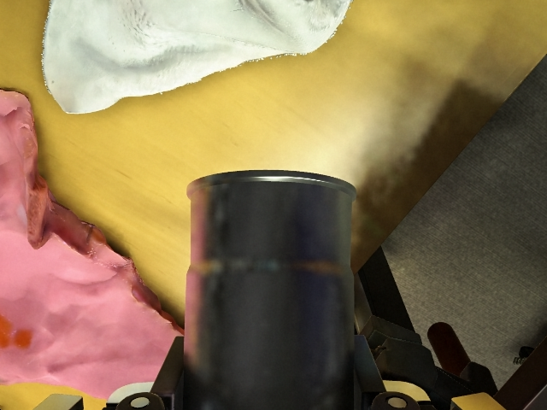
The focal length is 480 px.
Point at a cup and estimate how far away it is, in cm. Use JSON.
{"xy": [276, 304], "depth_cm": 13.2}
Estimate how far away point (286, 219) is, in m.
0.137
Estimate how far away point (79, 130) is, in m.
0.336
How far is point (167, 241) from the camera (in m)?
0.372
